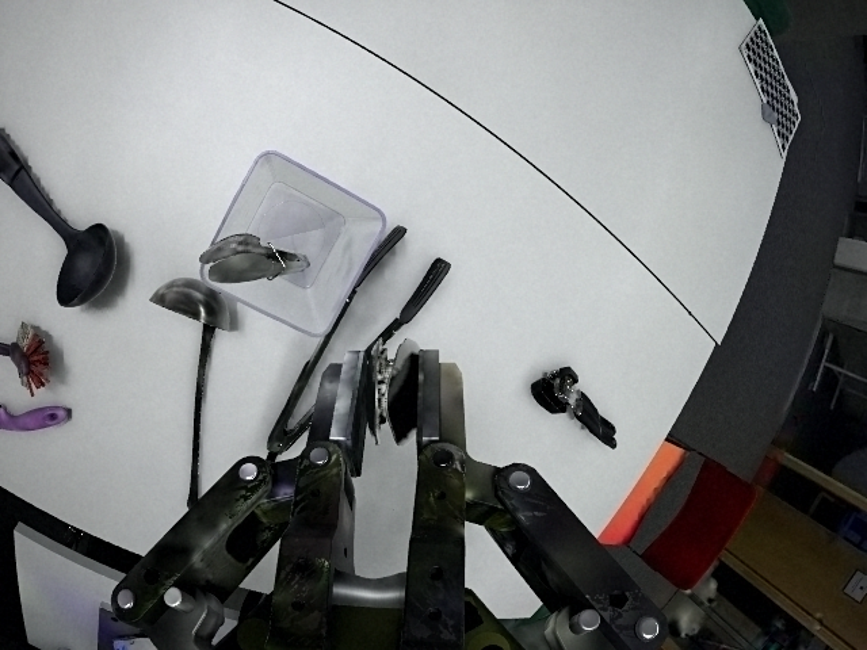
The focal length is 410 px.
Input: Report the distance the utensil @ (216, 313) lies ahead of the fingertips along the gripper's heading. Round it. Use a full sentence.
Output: The gripper's remaining advance to be level with the utensil @ (216, 313) is 18 cm.
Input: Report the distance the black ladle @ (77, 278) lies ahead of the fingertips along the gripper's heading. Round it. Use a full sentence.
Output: The gripper's remaining advance to be level with the black ladle is 19 cm.
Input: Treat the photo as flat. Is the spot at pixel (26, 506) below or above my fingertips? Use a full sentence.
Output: The spot at pixel (26, 506) appears below the fingertips in the photo.
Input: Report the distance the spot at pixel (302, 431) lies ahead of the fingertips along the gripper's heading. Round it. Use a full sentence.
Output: The gripper's remaining advance to be level with the spot at pixel (302, 431) is 18 cm.
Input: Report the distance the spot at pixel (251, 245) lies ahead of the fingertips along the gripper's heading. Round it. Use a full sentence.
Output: The gripper's remaining advance to be level with the spot at pixel (251, 245) is 18 cm.
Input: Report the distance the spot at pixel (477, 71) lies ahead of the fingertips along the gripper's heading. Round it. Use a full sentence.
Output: The gripper's remaining advance to be level with the spot at pixel (477, 71) is 43 cm.
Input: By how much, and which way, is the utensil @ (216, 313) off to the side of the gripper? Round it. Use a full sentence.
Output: The side offset from the fingertips to the utensil @ (216, 313) works out to 19 cm to the left.
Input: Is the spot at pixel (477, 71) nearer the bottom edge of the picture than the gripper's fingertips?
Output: No.
